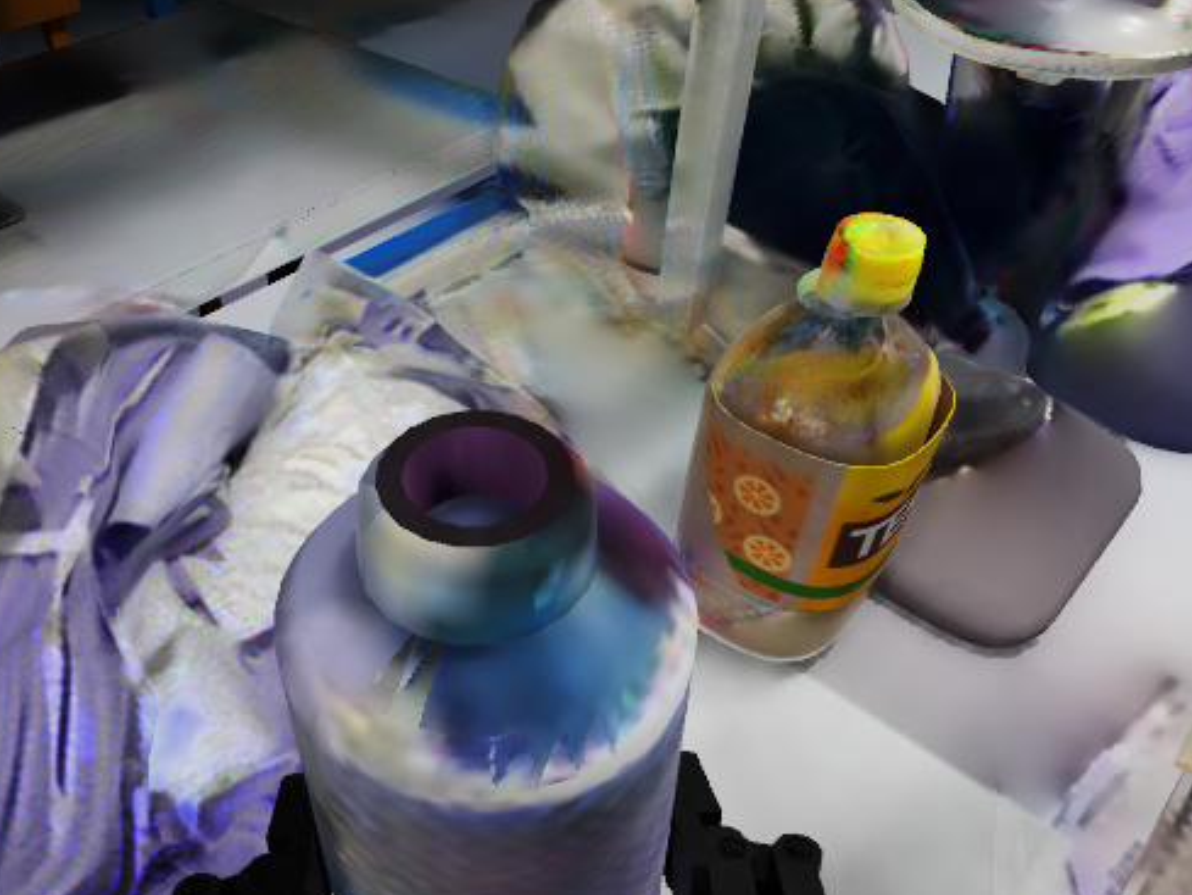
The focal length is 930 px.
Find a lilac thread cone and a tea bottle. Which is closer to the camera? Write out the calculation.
Lilac thread cone: at (525, 774), depth ≈ 9.9 cm
Tea bottle: at (791, 420), depth ≈ 36.3 cm
Comparison: 9.9 < 36.3
Closer: lilac thread cone
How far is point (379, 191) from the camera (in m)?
0.834
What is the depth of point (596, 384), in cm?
69.1
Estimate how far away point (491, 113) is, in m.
0.918
